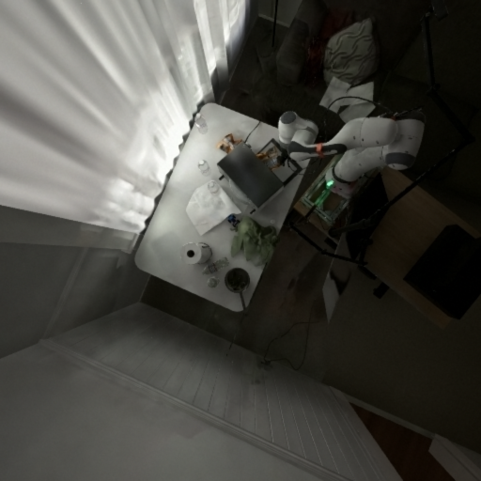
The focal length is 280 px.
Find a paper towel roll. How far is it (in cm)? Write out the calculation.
Position in the image: (185, 253)
Endpoints: (194, 243), (194, 263)
Apparent size = 263 - 243 = 20 px
Actual size ≈ 11.0 cm
Distance from the camera = focal length · actual size / apparent size = 280 · 11.0 / 20 = 154.0 cm
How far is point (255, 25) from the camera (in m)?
2.644
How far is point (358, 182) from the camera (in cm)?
165.4
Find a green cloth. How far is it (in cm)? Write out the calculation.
Position in the image: (249, 229)
Endpoints: (233, 239), (271, 257)
Apparent size = √((271 - 233)² + (257 - 239)²) = 42 px
Actual size ≈ 27.0 cm
Distance from the camera = focal length · actual size / apparent size = 280 · 27.0 / 42 = 180.0 cm
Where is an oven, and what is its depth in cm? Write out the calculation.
Position in the image: (252, 184)
Endpoints: (235, 146), (278, 193)
Apparent size = √((278 - 235)² + (193 - 146)²) = 64 px
Actual size ≈ 36.8 cm
Distance from the camera = focal length · actual size / apparent size = 280 · 36.8 / 64 = 161.0 cm
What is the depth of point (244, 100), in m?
2.606
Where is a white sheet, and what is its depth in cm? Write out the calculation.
Position in the image: (206, 219)
Endpoints: (204, 184), (223, 220)
Apparent size = √((223 - 204)² + (220 - 184)²) = 41 px
Actual size ≈ 27.4 cm
Distance from the camera = focal length · actual size / apparent size = 280 · 27.4 / 41 = 187.1 cm
